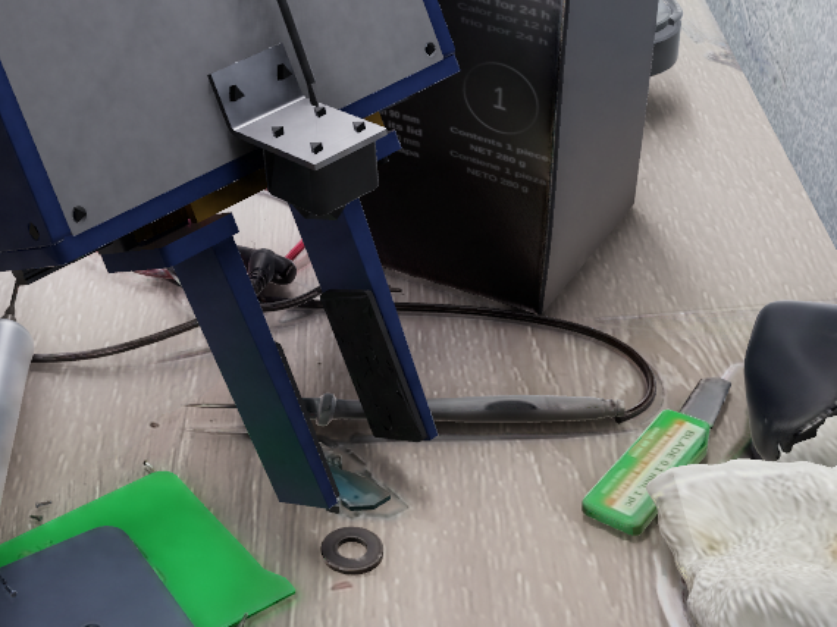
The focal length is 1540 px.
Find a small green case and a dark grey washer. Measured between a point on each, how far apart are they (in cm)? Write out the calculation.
Small green case: at (651, 458), depth ≈ 49.1 cm
Dark grey washer: at (363, 536), depth ≈ 47.1 cm
Gap across the image ≈ 9.5 cm
Depth gap = 49.1 - 47.1 = 2.0 cm
Distance = √(gap across the image² + depth gap²) = √(9.5² + 2.0²) = 9.7 cm
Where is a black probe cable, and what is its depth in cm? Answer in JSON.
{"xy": [638, 407], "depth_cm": 51.8}
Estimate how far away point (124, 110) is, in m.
0.418
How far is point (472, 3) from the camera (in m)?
0.518
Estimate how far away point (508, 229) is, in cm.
55.5
